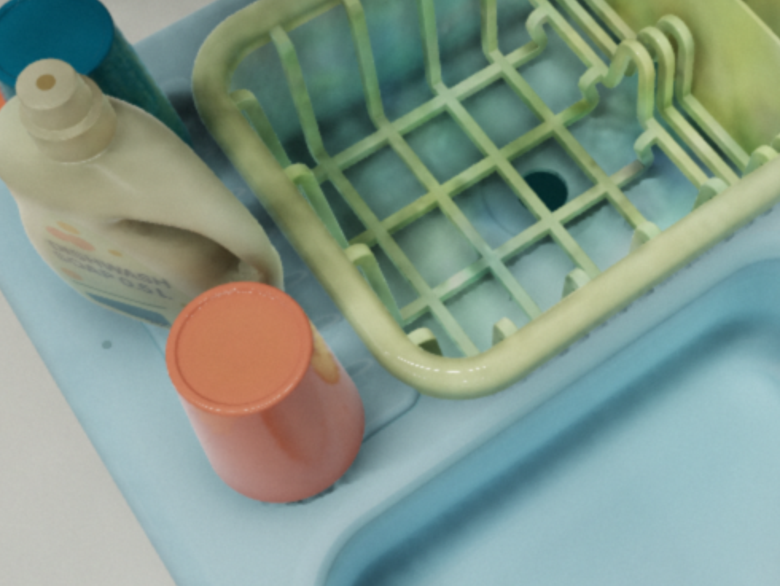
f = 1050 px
the red cup located at x=252, y=421_width: 3cm
viewer distance to the yellow green dish basket located at x=761, y=42: 32cm
true distance the yellow green dish basket located at x=761, y=42 to the red cup located at x=252, y=421: 20cm
the soap bottle located at x=115, y=222 range from camera: 22cm
